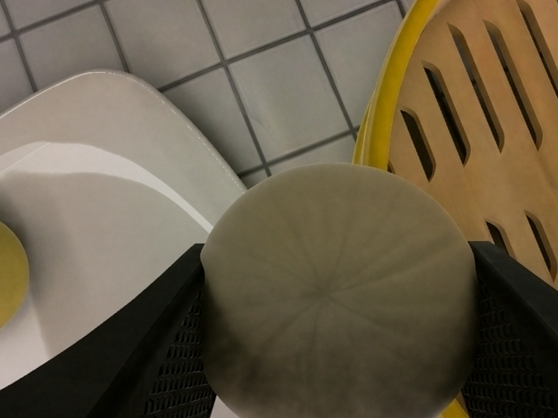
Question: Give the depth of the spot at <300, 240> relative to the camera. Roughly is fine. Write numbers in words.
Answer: three inches

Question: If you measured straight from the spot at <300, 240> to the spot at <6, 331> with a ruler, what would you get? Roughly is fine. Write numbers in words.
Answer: seven inches

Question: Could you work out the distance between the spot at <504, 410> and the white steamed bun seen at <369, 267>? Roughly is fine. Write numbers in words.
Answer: one inch

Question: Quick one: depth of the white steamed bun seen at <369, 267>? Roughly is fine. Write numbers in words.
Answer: three inches

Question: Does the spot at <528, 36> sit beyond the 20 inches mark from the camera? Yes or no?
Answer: no

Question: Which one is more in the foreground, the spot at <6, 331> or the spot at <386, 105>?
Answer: the spot at <386, 105>

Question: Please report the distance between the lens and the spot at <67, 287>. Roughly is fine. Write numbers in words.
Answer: eight inches

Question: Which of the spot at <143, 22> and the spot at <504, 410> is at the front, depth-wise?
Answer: the spot at <504, 410>

